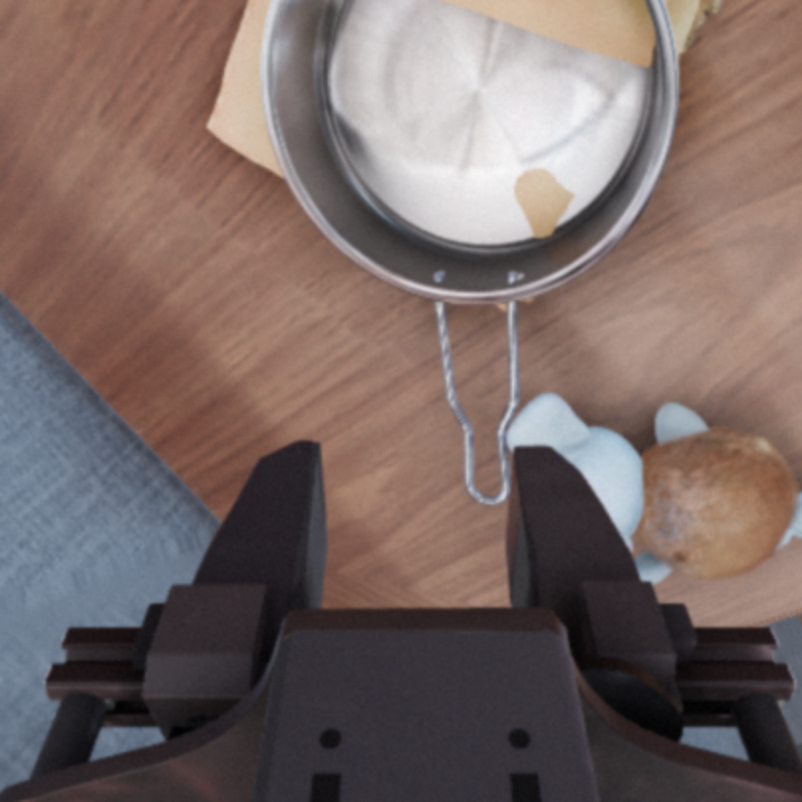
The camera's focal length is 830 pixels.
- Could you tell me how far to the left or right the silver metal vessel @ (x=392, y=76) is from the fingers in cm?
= left: 0.7
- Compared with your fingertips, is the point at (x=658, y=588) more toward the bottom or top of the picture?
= bottom
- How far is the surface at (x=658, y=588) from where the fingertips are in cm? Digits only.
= 16.8
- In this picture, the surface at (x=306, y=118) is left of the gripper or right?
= left
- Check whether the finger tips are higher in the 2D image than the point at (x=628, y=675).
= yes
